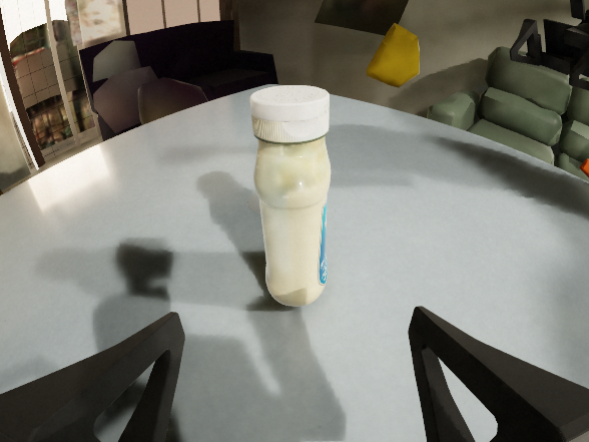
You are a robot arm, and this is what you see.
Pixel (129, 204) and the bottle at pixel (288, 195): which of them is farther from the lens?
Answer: pixel (129, 204)
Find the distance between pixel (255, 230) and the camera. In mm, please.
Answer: 279
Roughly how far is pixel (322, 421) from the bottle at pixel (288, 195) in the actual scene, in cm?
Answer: 12.3
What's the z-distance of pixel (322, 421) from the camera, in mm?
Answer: 145
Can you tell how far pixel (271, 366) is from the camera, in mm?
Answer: 174
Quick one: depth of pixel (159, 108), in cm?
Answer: 128.5
